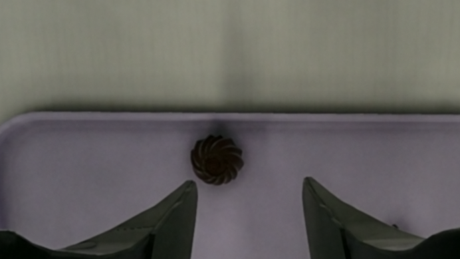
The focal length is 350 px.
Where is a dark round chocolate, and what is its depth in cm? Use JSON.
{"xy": [214, 160], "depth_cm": 18.3}
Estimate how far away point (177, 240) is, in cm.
10.9
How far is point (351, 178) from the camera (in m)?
0.211
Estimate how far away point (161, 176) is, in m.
0.204
